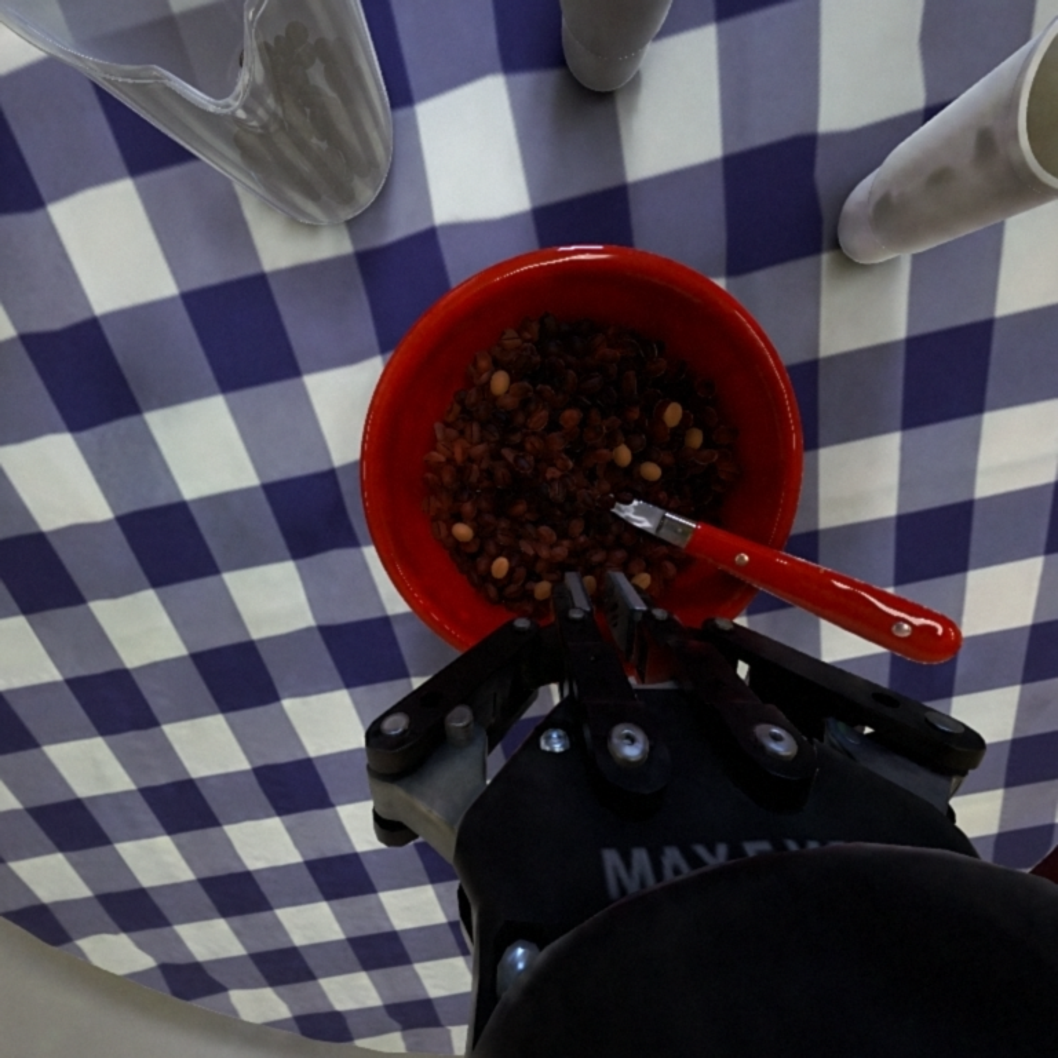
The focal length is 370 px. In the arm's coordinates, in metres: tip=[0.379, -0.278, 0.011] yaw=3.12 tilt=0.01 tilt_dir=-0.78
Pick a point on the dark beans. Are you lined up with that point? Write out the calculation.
Dark beans: at (571, 544)
Going straight down, the gripper lands at: (590, 587)
Error right in the image ≈ -0.008 m
Error up in the image ≈ 0.018 m
Image right, in the arm's axes = (cos(yaw), sin(yaw)) = (cos(3.12), sin(3.12)) = (-1.000, 0.022)
Image up, in the arm's axes = (-sin(yaw), cos(yaw)) = (-0.022, -1.000)
Move = error right × image right + error up × image up = -0.008 × (-1.000, 0.022) + 0.018 × (-0.022, -1.000) = (0.008, -0.018) m
Target = tip + move = (0.379, -0.278) + (0.008, -0.018) = (0.387, -0.296) m
Length of the move = √(0.008² + (-0.018)²) = 0.01970 m
Lined up (within 0.02 m)? 0.01970 < 0.02, so yes
